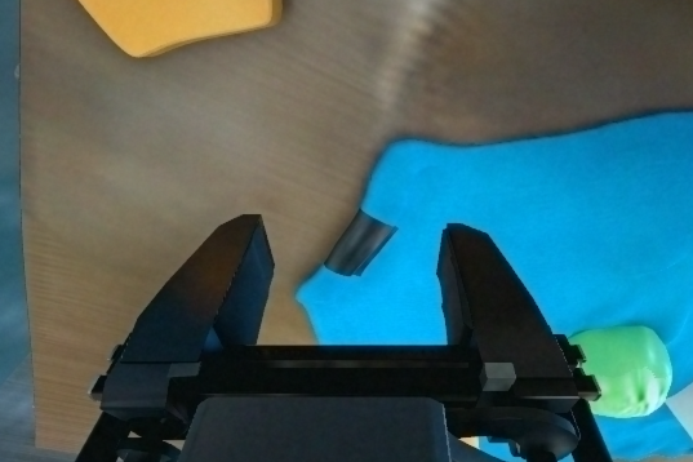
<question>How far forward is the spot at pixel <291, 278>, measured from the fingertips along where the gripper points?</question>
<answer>3.3cm</answer>
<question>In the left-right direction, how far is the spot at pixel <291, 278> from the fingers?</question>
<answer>3.6cm to the left</answer>
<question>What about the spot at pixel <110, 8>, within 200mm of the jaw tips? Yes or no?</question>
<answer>yes</answer>
